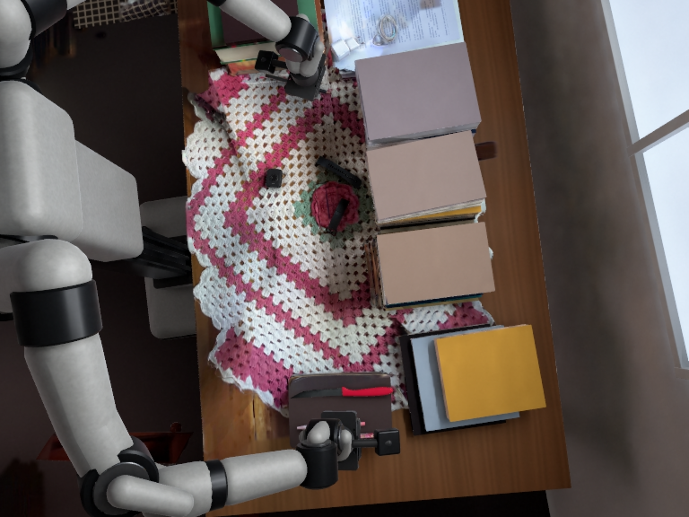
Estimate how far from the lens the paperback at (443,165) is. A rough figure will do.
Answer: 104 centimetres
Estimate how far from the lens the yellow book at (472,366) is. A rough figure will do.
Answer: 110 centimetres
Estimate how far from the lens the pale blue book at (431,398) is. A rough figure will do.
Answer: 113 centimetres
